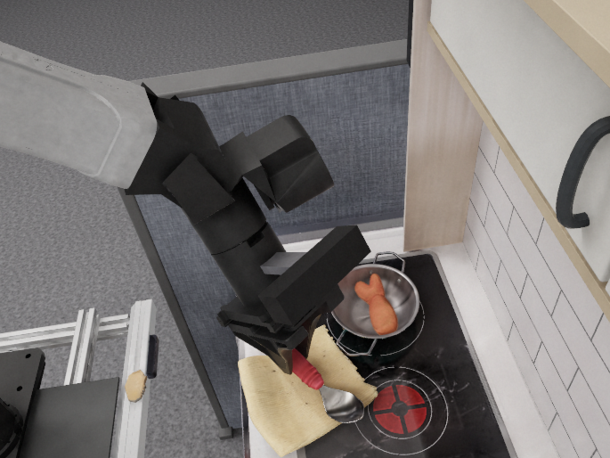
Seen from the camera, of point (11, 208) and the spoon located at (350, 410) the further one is point (11, 208).
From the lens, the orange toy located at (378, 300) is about 60.5 cm away.
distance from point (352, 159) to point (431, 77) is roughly 22.4 cm
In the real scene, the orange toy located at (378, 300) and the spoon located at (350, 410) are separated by 12.7 cm, point to point.
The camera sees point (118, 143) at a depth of 36.1 cm.
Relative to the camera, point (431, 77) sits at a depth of 52.6 cm.
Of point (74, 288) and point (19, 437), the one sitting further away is point (74, 288).
